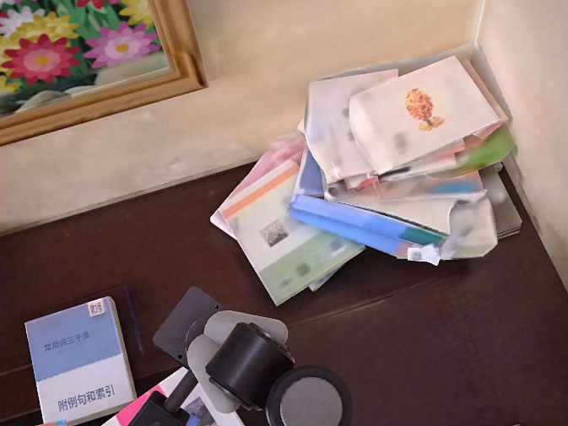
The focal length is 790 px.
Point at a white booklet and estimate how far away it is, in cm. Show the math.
Position in the image: (417, 116)
Opposite edges: (355, 140), (476, 86)
Apparent span = √((476 - 355)² + (140 - 86)²) = 133 px
True span ≈ 22.0 cm
Distance = focal length × true span / apparent span = 790 × 22.0 / 133 = 130.7 cm
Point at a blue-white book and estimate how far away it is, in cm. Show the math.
Position in the image: (89, 346)
Opposite edges: (66, 309), (92, 420)
Apparent span = √((92 - 66)² + (420 - 309)²) = 114 px
True span ≈ 18.8 cm
Distance = focal length × true span / apparent span = 790 × 18.8 / 114 = 130.3 cm
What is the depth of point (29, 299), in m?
1.33
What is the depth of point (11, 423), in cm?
124.0
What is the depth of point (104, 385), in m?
1.23
